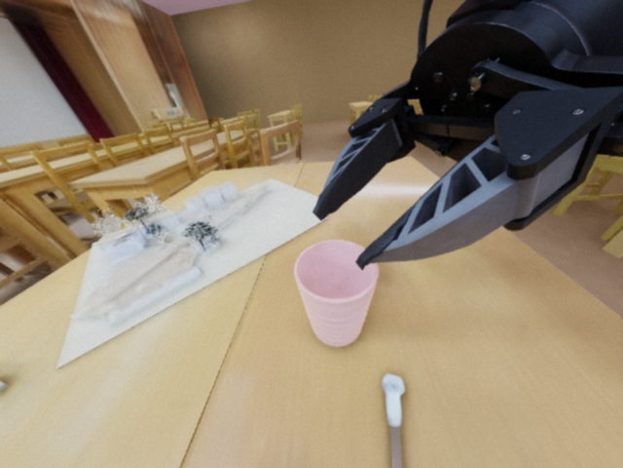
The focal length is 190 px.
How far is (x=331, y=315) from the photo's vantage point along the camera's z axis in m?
0.163

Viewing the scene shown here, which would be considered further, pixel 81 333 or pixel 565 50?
pixel 81 333

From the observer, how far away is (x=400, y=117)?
0.124 m

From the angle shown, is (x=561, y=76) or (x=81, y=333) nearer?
(x=561, y=76)

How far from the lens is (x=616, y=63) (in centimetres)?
5.9

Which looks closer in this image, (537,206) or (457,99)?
(537,206)

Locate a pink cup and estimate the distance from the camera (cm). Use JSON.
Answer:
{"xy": [330, 315], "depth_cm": 16.4}

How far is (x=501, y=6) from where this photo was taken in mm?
71

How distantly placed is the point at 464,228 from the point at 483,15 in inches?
3.37

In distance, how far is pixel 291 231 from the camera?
40.8 cm

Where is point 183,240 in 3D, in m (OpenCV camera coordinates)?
(-0.276, 0.014, 0.401)

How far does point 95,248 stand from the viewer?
0.429 metres

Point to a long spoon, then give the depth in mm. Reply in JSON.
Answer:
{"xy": [388, 382], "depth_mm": 179}

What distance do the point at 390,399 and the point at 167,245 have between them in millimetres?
454

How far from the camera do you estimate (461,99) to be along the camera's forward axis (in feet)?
0.328

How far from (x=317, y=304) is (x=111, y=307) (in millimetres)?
336

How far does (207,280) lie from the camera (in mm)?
317

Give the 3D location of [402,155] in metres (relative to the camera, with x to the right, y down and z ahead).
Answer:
(0.070, -0.060, 0.142)

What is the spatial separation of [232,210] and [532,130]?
1.709 ft
